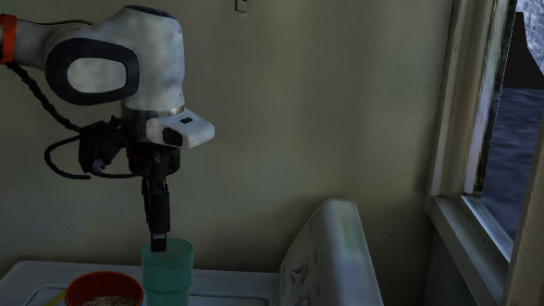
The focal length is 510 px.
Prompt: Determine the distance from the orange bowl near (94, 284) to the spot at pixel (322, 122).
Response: Roughly 51.4 cm.

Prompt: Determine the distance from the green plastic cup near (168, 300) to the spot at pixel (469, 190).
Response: Roughly 62.0 cm.

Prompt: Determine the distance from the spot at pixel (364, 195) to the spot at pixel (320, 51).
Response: Roughly 31.7 cm.

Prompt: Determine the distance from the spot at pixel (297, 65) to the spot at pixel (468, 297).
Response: Roughly 52.4 cm.

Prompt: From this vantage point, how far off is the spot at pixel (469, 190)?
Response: Roughly 102.0 cm.

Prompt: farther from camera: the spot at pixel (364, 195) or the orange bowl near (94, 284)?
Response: The spot at pixel (364, 195).

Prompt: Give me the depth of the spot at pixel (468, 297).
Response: Roughly 87.1 cm.

